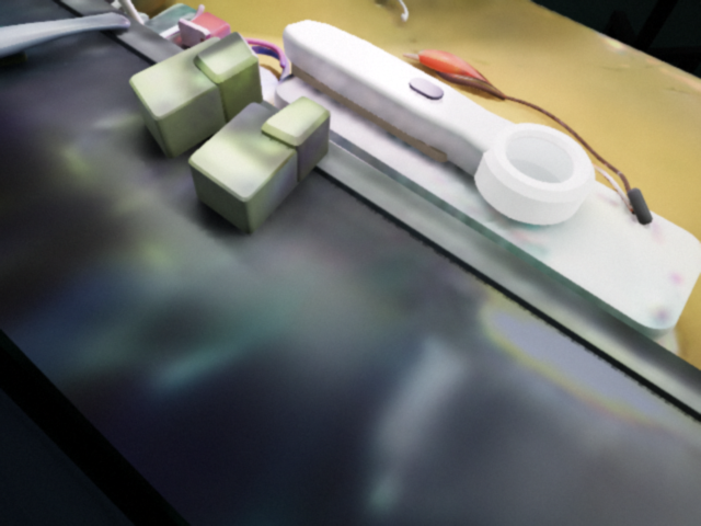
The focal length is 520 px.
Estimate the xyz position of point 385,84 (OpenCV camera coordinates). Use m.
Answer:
(0.014, -0.074, 0.218)

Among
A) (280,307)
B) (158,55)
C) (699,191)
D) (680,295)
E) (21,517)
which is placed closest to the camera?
(21,517)

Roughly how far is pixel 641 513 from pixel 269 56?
29.3 centimetres

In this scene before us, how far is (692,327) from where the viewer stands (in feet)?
0.747

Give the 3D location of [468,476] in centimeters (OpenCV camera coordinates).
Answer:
(2.2, 4.0, 9.8)

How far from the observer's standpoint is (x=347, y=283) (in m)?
0.121

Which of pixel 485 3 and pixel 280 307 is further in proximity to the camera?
pixel 485 3

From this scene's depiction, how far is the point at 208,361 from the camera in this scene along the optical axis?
0.106 meters

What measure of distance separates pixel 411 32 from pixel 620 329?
284mm

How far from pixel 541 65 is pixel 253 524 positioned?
33.6cm

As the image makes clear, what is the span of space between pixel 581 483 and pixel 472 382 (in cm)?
2.7

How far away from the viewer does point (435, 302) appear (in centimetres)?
12.0

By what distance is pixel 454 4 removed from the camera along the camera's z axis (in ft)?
1.230

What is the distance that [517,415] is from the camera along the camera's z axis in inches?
4.18

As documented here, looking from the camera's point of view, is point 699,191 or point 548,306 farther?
point 699,191

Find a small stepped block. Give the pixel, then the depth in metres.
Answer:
(241, 167), 0.121 metres

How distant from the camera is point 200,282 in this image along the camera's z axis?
117mm

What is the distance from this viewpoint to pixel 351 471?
9.6cm

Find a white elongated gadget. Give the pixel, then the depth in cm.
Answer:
(427, 117), 21.1 cm
